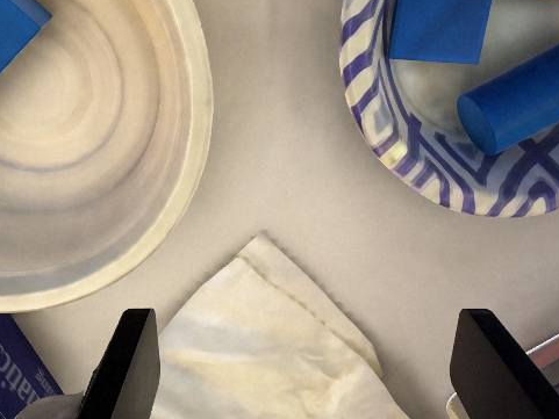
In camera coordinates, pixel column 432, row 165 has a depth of 0.200 meters.
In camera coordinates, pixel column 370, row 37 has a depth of 0.178 meters.
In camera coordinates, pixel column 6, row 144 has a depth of 0.203 meters.
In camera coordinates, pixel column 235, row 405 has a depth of 0.253 meters.
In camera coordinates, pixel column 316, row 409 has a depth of 0.261 meters.
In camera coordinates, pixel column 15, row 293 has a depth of 0.170 meters.
